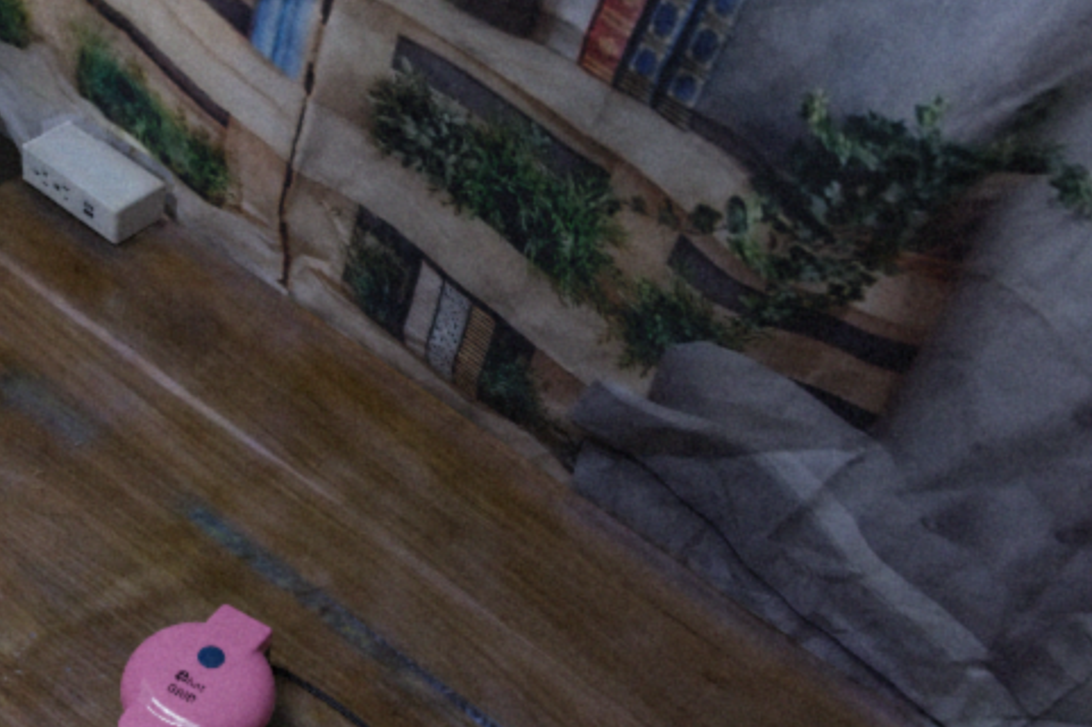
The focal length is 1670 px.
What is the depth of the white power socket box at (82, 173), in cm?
171.5
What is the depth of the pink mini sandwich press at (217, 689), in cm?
130.1
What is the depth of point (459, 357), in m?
1.531
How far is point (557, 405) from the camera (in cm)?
146.7
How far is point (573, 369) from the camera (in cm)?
142.7
